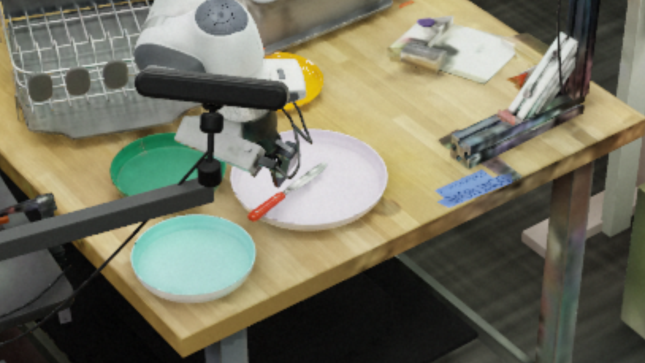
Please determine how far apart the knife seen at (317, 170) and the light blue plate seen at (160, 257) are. about 0.31 m
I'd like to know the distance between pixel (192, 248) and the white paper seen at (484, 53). about 0.70 m
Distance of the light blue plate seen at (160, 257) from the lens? about 2.56 m
